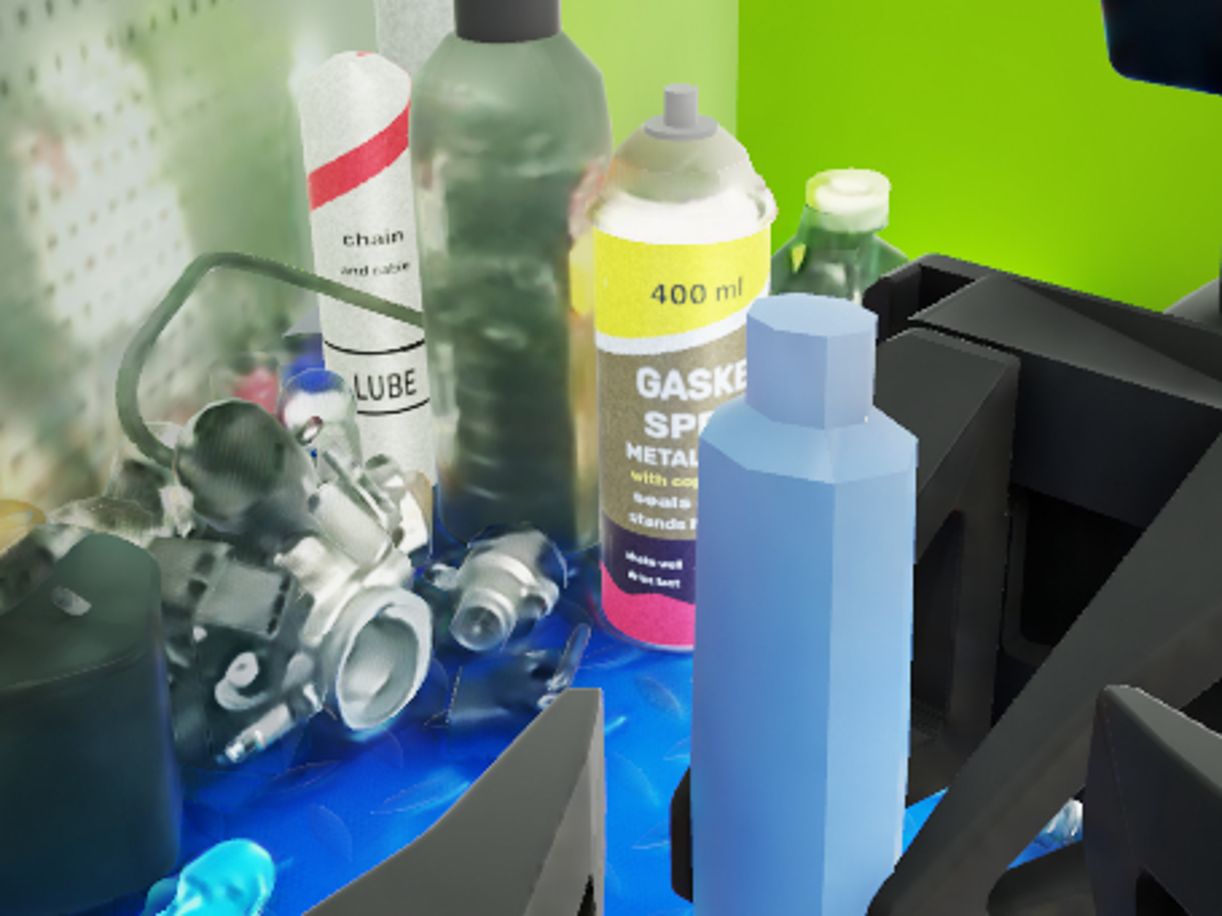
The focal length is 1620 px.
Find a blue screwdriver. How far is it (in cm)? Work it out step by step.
Position in the image: (836, 605)
Edge pixels: (695, 602), (912, 608)
Apparent size = √((912 - 695)² + (608 - 602)²) = 217 px
Real size ≈ 2.1 cm
Depth = focal length · real size / apparent size = 1620 · 2.1 / 217 = 15.7 cm
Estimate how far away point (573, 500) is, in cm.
64.4
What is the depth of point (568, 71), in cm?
58.0
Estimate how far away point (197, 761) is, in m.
0.509
